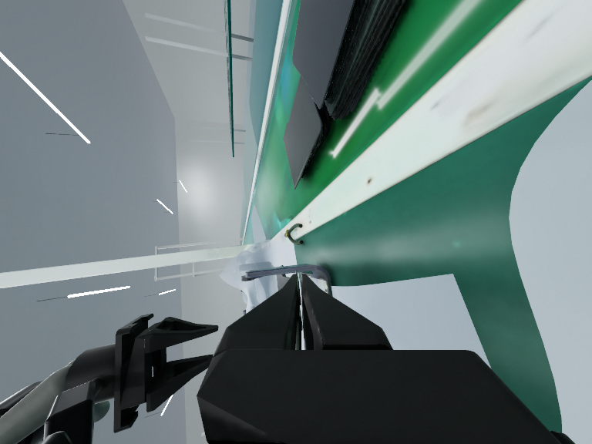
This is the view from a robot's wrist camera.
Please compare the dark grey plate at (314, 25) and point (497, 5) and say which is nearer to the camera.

point (497, 5)

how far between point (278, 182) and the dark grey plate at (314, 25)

432 mm

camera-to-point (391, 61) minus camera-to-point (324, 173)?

-142 mm

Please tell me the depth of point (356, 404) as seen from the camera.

39 mm

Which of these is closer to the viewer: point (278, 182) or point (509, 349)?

point (509, 349)

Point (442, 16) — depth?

134 mm

